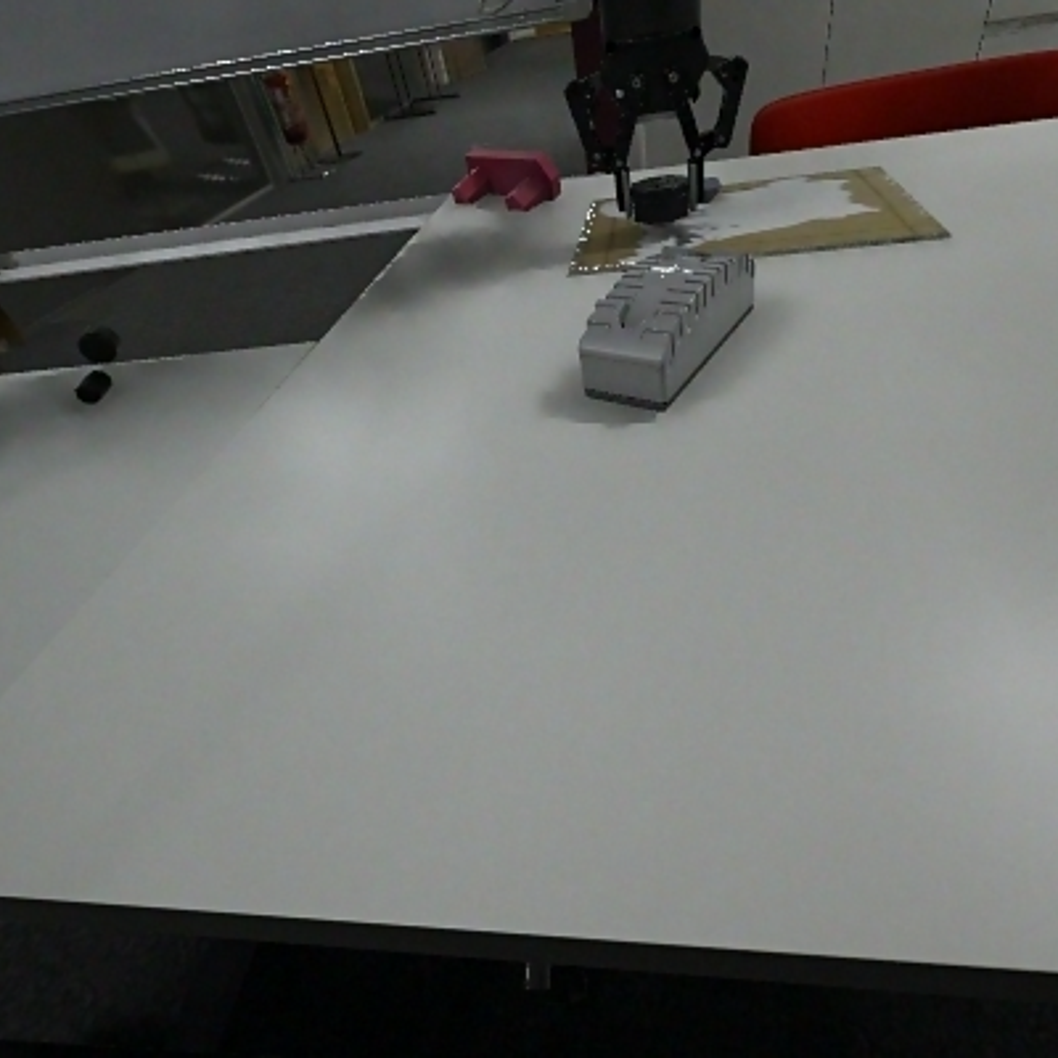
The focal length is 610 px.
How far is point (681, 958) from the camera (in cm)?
16.1
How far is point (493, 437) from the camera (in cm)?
34.0
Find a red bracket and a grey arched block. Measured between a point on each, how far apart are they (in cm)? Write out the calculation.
Red bracket: at (535, 178), depth ≈ 66.4 cm
Grey arched block: at (646, 329), depth ≈ 32.0 cm
Difference across the image ≈ 29.3 cm
Depth difference = 66.4 - 32.0 = 34.4 cm
Total distance = sqrt(difference across the image^2 + depth difference^2) = sqrt(29.3^2 + 34.4^2) = 45.2 cm
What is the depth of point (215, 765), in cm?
20.9
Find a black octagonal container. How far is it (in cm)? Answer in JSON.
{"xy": [662, 207], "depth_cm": 51.6}
